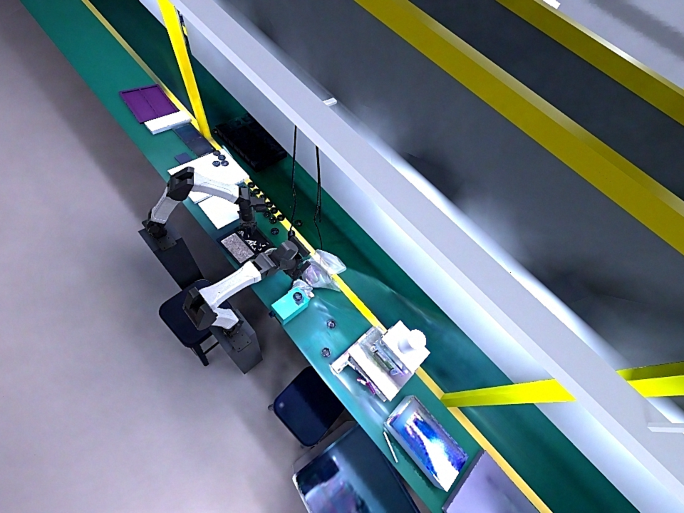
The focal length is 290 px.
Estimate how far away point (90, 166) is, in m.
2.336
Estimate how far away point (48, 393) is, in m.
1.625
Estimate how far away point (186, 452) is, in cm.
163.5
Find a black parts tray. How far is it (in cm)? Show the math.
Position in the image: (259, 236)
Edges: (228, 253), (262, 232)
Span in pixels = sqrt((262 - 228)**2 + (253 - 232)**2) = 40 px
True span ~ 20.1 cm
Depth = focal length * true span / span in pixels = 290 * 20.1 / 40 = 145.7 cm
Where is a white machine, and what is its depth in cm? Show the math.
Position in the image: (381, 360)
Edges: (361, 337), (409, 378)
Span in pixels = sqrt((409 - 361)**2 + (378 - 337)**2) = 63 px
True span ~ 28.1 cm
Depth = focal length * true span / span in pixels = 290 * 28.1 / 63 = 129.3 cm
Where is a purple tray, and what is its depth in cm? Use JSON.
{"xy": [149, 100], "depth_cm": 180.5}
